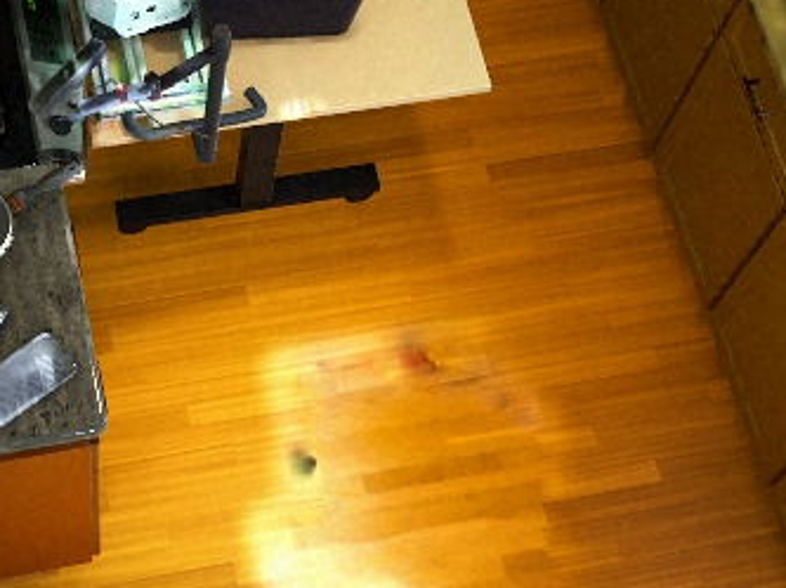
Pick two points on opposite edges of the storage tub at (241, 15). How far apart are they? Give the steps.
Real span ≈ 33.7 cm
Opposite edges: (196, 10), (358, 8)
Apparent span = √((358 - 196)² + (10 - 8)²) = 162 px
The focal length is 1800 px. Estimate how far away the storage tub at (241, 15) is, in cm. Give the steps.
Depth = focal length × real span / apparent span = 1800 × 33.7 / 162 = 374.4 cm
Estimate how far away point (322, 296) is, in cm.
447.9
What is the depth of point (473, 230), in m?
4.587
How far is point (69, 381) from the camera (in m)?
3.360
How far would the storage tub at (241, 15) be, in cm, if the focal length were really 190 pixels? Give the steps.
Depth = focal length × real span / apparent span = 190 × 33.7 / 162 = 39.5 cm
